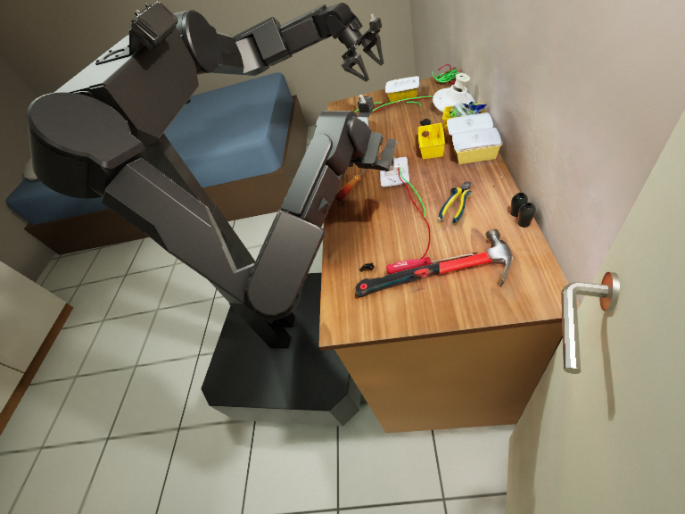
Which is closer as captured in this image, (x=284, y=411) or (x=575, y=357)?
(x=575, y=357)

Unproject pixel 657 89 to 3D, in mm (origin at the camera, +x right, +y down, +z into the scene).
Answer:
(353, -187, 385)

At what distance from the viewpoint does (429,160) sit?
1018 millimetres

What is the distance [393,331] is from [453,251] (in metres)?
0.241

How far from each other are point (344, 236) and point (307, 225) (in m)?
0.352

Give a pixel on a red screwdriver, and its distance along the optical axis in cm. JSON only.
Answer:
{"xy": [397, 267], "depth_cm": 76.9}

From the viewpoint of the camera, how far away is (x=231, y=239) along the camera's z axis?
1.052 meters

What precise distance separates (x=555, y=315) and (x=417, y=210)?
40.1 centimetres

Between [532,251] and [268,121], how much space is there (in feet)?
6.011

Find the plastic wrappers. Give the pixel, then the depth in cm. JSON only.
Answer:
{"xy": [458, 110], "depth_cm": 106.0}

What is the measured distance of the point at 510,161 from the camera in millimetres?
893

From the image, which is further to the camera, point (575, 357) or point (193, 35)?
point (193, 35)

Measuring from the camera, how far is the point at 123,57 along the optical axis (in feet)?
1.937

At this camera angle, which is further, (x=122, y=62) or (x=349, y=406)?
(x=349, y=406)

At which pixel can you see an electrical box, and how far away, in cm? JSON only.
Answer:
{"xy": [480, 140], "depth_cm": 92.9}

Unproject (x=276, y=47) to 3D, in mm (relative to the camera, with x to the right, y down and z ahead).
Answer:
(-202, -636, 1046)

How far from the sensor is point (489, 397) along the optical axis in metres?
1.024

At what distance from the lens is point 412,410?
3.651 ft

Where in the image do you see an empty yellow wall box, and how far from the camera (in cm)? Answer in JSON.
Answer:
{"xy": [426, 147], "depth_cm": 98.7}

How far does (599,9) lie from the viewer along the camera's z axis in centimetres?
45.8

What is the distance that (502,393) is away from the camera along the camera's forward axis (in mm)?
995
